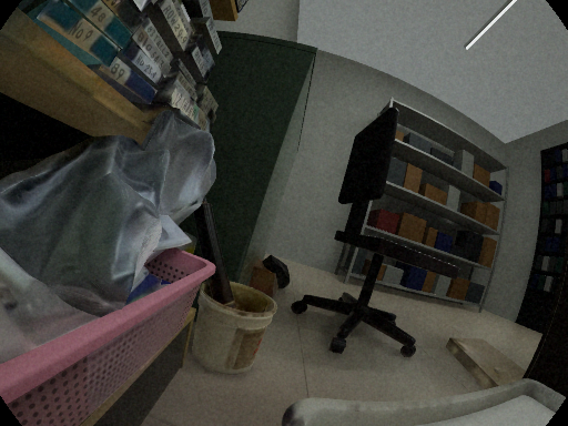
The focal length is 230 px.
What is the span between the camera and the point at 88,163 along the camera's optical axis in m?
0.163

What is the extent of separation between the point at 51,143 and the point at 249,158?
0.526 meters

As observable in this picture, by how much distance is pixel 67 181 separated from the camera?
0.504 ft

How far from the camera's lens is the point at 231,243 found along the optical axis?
629mm

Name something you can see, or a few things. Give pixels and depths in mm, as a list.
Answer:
- cream bucket [233, 327]: 418 mm
- black swivel chair [372, 174]: 697 mm

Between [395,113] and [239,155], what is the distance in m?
0.531

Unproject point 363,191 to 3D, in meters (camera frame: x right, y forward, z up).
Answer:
(0.261, 0.733, 0.071)

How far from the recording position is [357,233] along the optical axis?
80.5 centimetres

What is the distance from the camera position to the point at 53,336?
7.4 cm

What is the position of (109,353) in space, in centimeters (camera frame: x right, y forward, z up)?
(-13.1, 11.7, -10.5)

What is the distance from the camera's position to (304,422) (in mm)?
114

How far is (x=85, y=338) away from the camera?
7.8 cm

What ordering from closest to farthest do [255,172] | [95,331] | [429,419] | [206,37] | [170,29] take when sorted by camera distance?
[95,331] < [429,419] < [170,29] < [206,37] < [255,172]

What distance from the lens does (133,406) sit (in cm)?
18.2

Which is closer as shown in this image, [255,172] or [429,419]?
[429,419]

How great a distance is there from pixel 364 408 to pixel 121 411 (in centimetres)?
26.5

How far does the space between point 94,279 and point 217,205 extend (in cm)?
51.1

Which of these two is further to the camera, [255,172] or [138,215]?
[255,172]
